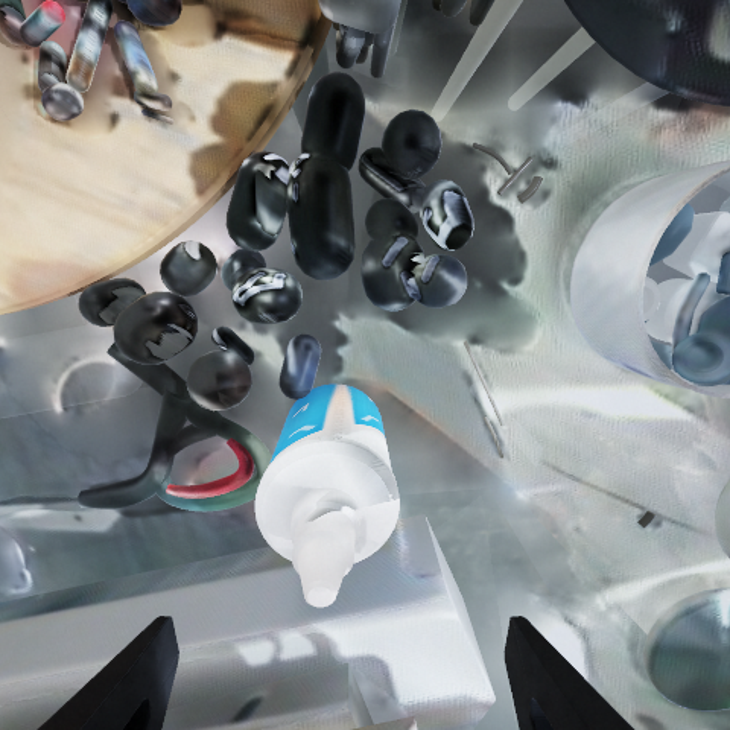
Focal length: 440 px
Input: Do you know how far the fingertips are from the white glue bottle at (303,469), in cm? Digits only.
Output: 4.6
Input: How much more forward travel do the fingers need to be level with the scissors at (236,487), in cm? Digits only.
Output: 9.4
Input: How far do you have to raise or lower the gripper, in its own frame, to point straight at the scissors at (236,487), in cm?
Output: down by 2.9
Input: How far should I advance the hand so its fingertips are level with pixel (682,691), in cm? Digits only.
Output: 8.3
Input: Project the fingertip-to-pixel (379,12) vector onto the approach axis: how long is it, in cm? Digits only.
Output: 8.2
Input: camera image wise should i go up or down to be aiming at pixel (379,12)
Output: up
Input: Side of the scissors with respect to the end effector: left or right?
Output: left
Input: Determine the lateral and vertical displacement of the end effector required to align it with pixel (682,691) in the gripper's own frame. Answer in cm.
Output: right by 17.9, then down by 15.2
